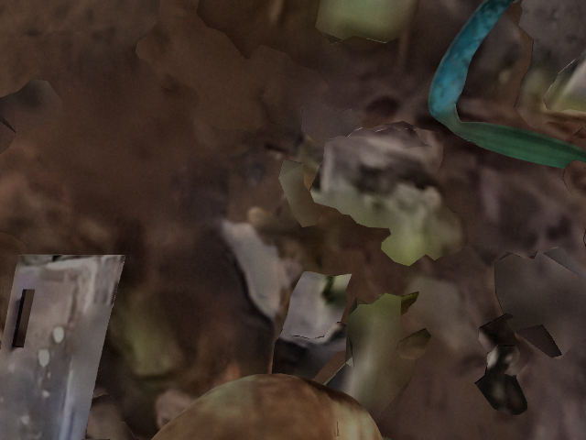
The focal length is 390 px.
The 3D distance between the blue green strip @ (x=449, y=77) and pixel (x=307, y=430) comes to 107 mm.
As far as I can tell, the blue green strip @ (x=449, y=77) is 120 mm from the camera.
The actual distance between pixel (x=62, y=385) and pixel (x=22, y=383) is close to 15 mm.
Relative to the camera, pixel (x=61, y=425) sits at a depth of 128 mm.
Comparing pixel (x=62, y=385) and pixel (x=307, y=430), the smaller distance from the camera belongs to pixel (x=307, y=430).
